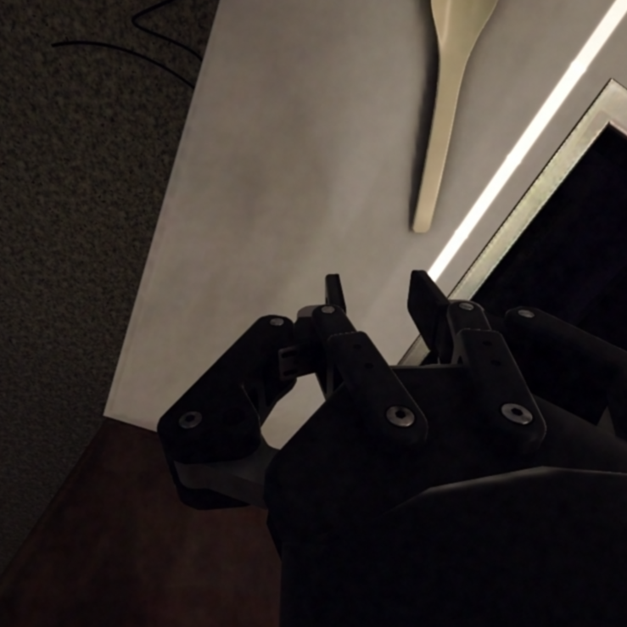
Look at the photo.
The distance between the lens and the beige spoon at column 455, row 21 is 18 cm.
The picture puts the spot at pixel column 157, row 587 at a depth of 23 cm.
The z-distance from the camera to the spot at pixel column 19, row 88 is 91 cm.
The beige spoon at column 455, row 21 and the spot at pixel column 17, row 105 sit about 122 cm from each other.
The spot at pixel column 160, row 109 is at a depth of 94 cm.
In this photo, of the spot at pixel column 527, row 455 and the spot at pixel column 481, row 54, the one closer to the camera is the spot at pixel column 527, row 455.
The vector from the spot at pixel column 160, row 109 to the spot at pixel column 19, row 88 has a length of 36 cm.
